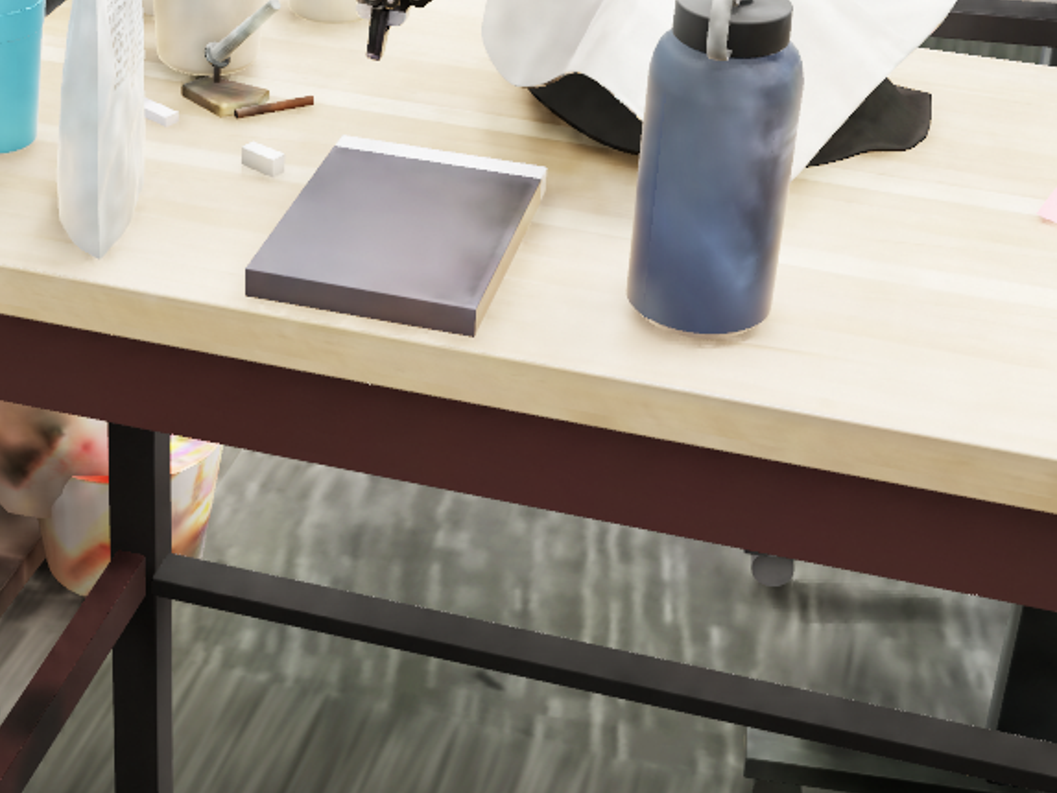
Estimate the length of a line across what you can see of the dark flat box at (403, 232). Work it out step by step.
True size: about 15.4 cm
Opposite edges: (285, 211), (516, 253)
Size in the image = sqrt((516 - 285)^2 + (253 - 211)^2) = 235 px
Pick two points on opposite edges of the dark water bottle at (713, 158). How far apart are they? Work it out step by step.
True size: about 9.1 cm
Opposite edges: (640, 148), (791, 170)
Size in the image = sqrt((791 - 640)^2 + (170 - 148)^2) = 153 px
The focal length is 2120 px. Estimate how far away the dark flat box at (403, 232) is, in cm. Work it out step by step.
Distance = focal length * true size / size in the image = 2120 * 15.4 / 235 = 138.9 cm
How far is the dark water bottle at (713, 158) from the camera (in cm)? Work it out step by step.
Distance = focal length * true size / size in the image = 2120 * 9.1 / 153 = 126.1 cm
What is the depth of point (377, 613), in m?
2.100
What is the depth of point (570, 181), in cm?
150.4
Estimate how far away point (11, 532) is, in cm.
273.2
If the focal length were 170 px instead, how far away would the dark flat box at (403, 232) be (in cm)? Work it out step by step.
Distance = focal length * true size / size in the image = 170 * 15.4 / 235 = 11.1 cm
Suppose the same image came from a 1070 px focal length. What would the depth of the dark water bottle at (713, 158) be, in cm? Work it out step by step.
Distance = focal length * true size / size in the image = 1070 * 9.1 / 153 = 63.6 cm
